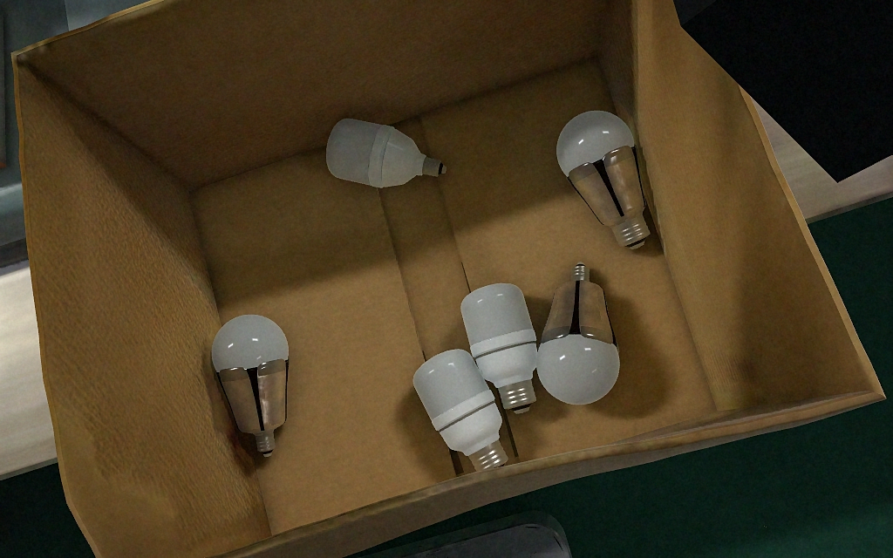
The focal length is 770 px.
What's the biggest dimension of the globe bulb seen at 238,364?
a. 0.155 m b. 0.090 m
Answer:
b. 0.090 m
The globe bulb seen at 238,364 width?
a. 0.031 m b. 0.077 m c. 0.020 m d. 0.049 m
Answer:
d. 0.049 m
